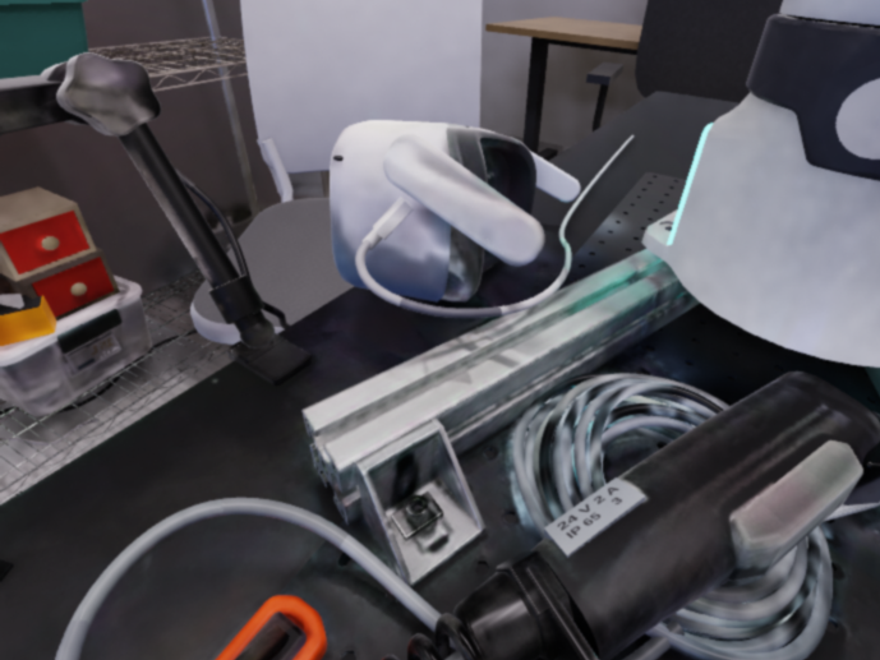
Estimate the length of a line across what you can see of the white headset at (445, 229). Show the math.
True size ~ 10.4 cm
Opposite edges: (434, 301), (463, 125)
Size in the image = sqrt((463 - 434)**2 + (301 - 125)**2) = 178 px
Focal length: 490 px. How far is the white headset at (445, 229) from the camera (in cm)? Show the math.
Distance from the camera = focal length * true size / size in the image = 490 * 10.4 / 178 = 28.6 cm
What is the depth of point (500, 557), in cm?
20.5
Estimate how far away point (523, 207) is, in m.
0.43
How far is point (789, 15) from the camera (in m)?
0.23
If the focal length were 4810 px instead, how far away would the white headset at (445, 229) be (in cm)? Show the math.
Distance from the camera = focal length * true size / size in the image = 4810 * 10.4 / 178 = 281.0 cm
